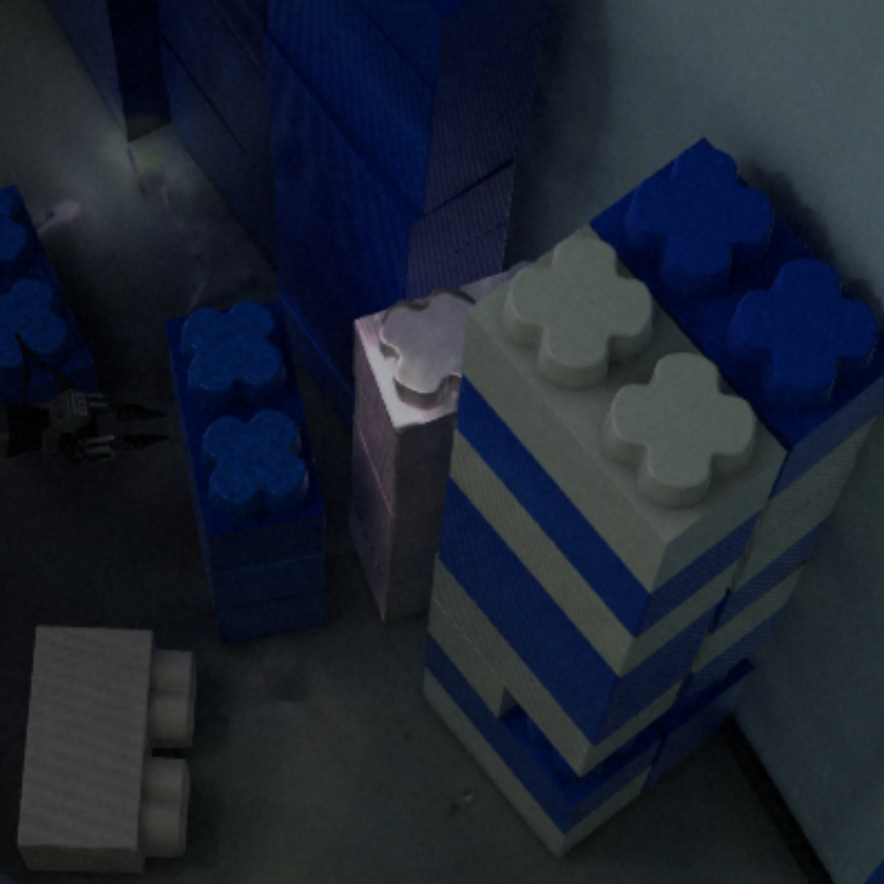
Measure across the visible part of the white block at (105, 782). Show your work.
Physical size ≈ 32.2 cm
Edge pixels: (99, 872), (116, 629)
Apparent size = sqrt((116 - 99)^2 + (872 - 629)^2) = 244 px
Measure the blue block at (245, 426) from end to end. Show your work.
Physical size ≈ 33.0 cm
Edge pixels: (223, 310), (271, 562)
Apparent size = sqrt((271 - 223)^2 + (562 - 310)^2) = 257 px
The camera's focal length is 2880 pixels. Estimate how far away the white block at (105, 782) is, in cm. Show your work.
Depth = focal length * physical size / apparent size = 2880 * 32.2 / 244 = 380.1 cm
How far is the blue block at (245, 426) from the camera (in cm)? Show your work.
Depth = focal length * physical size / apparent size = 2880 * 33.0 / 257 = 369.8 cm
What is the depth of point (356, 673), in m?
4.001
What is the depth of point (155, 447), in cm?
408.1
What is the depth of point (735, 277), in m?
2.772
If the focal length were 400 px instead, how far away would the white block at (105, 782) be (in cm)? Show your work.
Depth = focal length * physical size / apparent size = 400 * 32.2 / 244 = 52.8 cm
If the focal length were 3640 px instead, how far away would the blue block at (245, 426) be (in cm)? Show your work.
Depth = focal length * physical size / apparent size = 3640 * 33.0 / 257 = 467.4 cm
